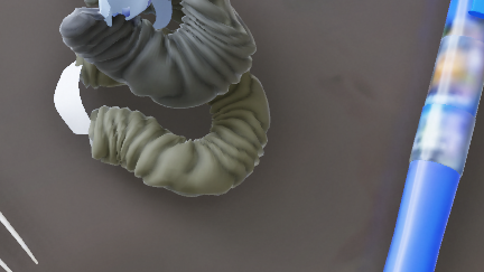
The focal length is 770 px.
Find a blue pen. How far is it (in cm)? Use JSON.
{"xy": [468, 55], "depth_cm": 21.7}
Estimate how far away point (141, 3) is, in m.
0.195
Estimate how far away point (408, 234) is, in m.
0.209
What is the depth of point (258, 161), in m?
0.214
